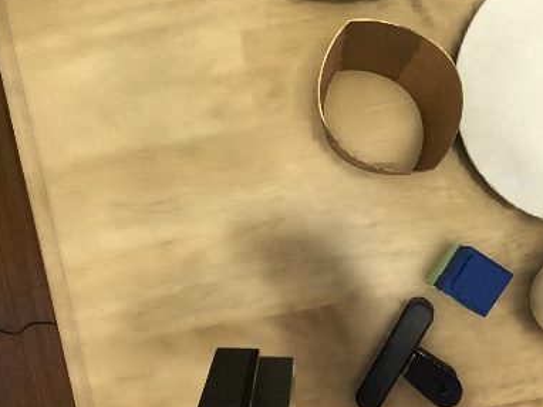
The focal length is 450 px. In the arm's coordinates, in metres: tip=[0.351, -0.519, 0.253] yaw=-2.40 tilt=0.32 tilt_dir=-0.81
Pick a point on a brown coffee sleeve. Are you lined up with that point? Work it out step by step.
Brown coffee sleeve: at (438, 108)
Where the gripper would land: (297, 271)
Error right in the picture ≈ 0.087 m
Error up in the picture ≈ 0.102 m
Picture right, in the arm's axes = (cos(yaw), sin(yaw)) = (cos(-2.40), sin(-2.40)) = (-0.737, -0.675)
Picture up, in the arm's axes = (-sin(yaw), cos(yaw)) = (0.675, -0.737)
Move = error right × picture right + error up × picture up = 0.087 × (-0.737, -0.675) + 0.102 × (0.675, -0.737) = (0.005, -0.134) m
Target = tip + move = (0.351, -0.519) + (0.005, -0.134) = (0.356, -0.653) m
Length of the move = √(0.005² + (-0.134)²) = 0.134 m
Lined up (within 0.02 m)? 0.134 ≥ 0.02, so no
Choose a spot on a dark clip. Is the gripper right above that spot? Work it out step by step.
Dark clip: at (401, 339)
Where the gripper would land: (297, 271)
Error right in the picture ≈ 0.069 m
Error up in the picture ≈ -0.044 m
Picture right, in the arm's axes = (cos(yaw), sin(yaw)) = (cos(-2.40), sin(-2.40)) = (-0.737, -0.675)
Picture up, in the arm's axes = (-sin(yaw), cos(yaw)) = (0.675, -0.737)
Move = error right × picture right + error up × picture up = 0.069 × (-0.737, -0.675) + (-0.044) × (0.675, -0.737) = (-0.081, -0.014) m
Target = tip + move = (0.351, -0.519) + (-0.081, -0.014) = (0.270, -0.533) m
Length of the move = √((-0.081)² + (-0.014)²) = 0.082 m
Lined up (within 0.02 m)? 0.082 ≥ 0.02, so no
